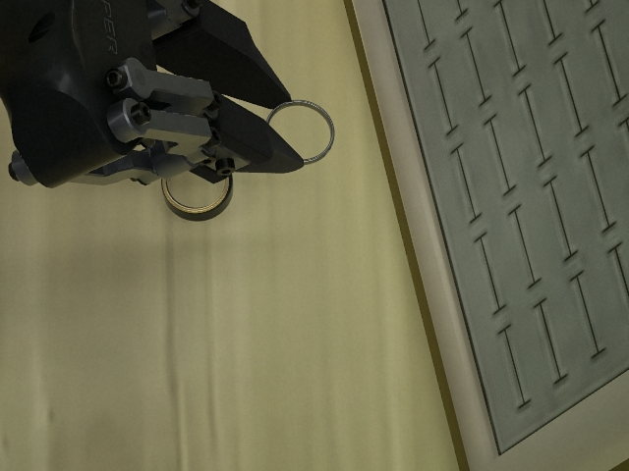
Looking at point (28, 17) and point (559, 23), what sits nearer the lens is point (28, 17).
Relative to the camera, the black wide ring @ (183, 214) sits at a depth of seventy-five centimetres.
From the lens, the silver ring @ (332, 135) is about seventy centimetres away.
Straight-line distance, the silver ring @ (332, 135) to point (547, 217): seven centimetres.
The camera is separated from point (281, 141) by sixty-seven centimetres.
